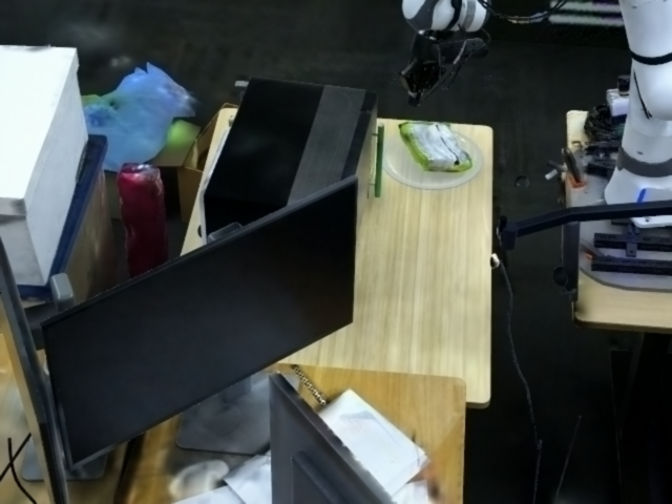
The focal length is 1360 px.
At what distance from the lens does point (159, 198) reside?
10.810 ft

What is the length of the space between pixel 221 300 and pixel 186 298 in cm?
7.9

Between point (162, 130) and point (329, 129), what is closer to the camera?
point (329, 129)

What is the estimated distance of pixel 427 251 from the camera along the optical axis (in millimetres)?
3043

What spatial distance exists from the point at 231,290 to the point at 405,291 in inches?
29.35

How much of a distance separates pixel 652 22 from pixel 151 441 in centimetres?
120.8

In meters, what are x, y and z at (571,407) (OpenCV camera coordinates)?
(0.622, 0.412, 3.587)

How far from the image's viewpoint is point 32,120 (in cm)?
282.0

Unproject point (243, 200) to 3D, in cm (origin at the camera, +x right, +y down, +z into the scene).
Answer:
(-18.9, -10.6, 276.5)

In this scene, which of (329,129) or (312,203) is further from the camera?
(329,129)

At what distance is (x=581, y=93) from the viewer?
4616mm

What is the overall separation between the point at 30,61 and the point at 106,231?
1.720ft

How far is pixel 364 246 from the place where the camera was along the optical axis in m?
3.05

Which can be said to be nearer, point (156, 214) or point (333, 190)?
point (333, 190)

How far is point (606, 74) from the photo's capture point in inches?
185.14

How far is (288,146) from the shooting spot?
2.90 metres

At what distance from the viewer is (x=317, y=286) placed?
2.42 m
